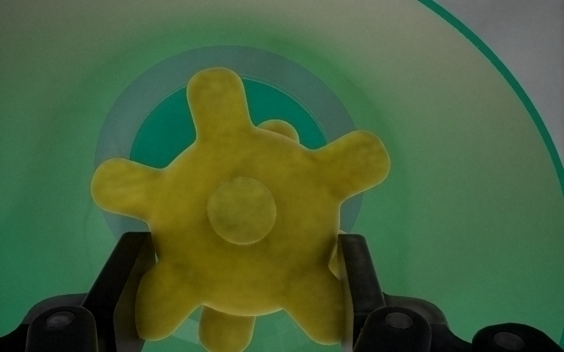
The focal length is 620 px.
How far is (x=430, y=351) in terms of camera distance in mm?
112

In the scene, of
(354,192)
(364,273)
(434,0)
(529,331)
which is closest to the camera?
(529,331)

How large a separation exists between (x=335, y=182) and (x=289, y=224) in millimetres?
17

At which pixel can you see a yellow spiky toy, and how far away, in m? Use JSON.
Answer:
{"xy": [280, 231], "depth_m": 0.140}

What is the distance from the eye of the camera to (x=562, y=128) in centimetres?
20.5

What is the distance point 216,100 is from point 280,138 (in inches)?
0.74

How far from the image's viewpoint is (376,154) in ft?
0.485

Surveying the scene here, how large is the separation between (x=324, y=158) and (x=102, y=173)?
0.055m

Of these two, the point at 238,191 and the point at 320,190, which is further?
the point at 320,190

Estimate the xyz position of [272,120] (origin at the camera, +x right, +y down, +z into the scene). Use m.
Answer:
(-0.003, -0.016, 0.184)

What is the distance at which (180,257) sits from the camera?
0.143 metres

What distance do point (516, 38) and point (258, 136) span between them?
0.316ft

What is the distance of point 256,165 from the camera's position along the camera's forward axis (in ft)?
0.469

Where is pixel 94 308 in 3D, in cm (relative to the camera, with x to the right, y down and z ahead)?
(-3.6, 2.6, 12.0)

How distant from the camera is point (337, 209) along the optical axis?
155 millimetres

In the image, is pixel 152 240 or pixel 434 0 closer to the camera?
pixel 152 240

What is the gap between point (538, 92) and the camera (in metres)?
0.201

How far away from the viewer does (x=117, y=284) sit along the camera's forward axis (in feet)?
0.421
